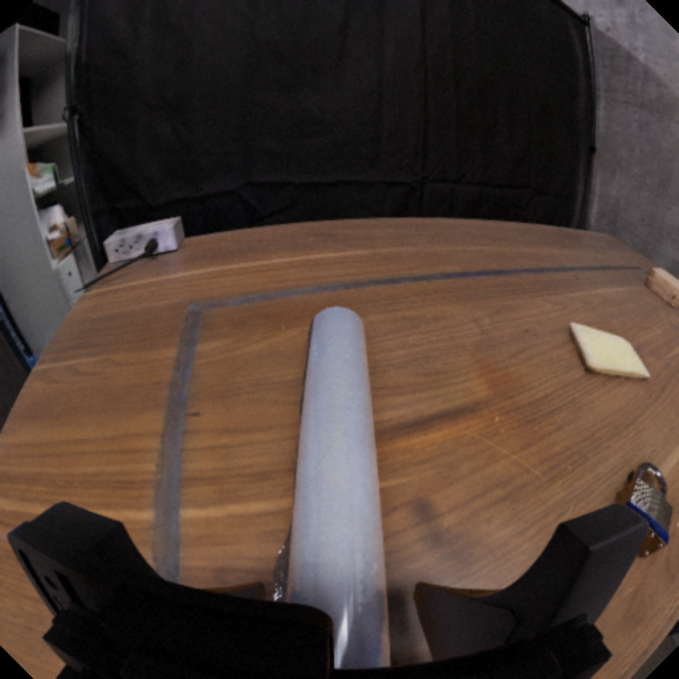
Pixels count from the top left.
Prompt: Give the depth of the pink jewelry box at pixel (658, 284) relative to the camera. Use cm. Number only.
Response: 43.4

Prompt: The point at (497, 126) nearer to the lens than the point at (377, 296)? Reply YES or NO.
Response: NO.

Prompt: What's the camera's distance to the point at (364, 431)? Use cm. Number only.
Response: 17.0

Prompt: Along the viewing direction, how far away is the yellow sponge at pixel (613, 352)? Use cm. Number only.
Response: 26.8

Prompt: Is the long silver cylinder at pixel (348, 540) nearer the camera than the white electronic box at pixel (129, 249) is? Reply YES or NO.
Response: YES.

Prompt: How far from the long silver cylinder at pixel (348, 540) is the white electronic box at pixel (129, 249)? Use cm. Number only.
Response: 55.0

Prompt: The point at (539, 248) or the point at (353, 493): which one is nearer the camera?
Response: point at (353, 493)

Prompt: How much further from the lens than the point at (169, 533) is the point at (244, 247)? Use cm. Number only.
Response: 33.2

